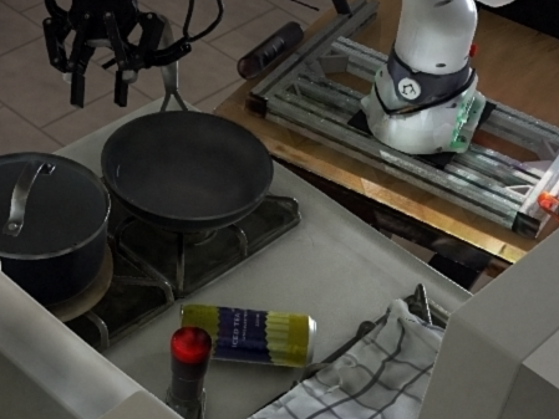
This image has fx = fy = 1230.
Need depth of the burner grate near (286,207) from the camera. Approx. 1.55 m
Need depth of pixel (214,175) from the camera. Approx. 1.52 m
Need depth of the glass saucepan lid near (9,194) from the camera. Approx. 1.29 m
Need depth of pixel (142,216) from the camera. Approx. 1.41 m
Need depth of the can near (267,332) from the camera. Approx. 1.31 m
